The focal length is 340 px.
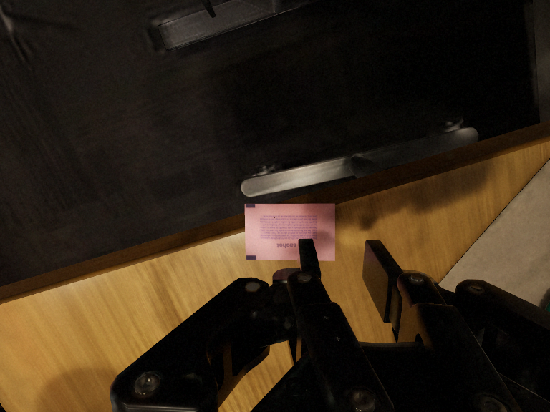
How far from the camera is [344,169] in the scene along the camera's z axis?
0.856 meters

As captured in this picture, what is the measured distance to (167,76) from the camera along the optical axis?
905mm

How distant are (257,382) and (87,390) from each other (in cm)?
12.1

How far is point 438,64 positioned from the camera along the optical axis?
889mm

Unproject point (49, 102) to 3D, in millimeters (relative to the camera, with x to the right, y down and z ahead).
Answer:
(-614, -282, 929)

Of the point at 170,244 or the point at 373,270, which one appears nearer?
the point at 373,270

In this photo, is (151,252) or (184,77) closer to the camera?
(151,252)

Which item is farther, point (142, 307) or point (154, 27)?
point (154, 27)

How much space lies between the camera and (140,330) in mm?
225

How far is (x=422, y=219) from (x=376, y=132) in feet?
2.626

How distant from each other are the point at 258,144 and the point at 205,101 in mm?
183

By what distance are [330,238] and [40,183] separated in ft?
3.550

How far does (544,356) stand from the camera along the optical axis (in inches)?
3.76

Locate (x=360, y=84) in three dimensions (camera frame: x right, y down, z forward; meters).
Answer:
(0.228, -0.325, 0.906)

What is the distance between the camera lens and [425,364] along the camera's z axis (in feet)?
0.283

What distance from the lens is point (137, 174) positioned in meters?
0.991

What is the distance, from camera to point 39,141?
3.158ft
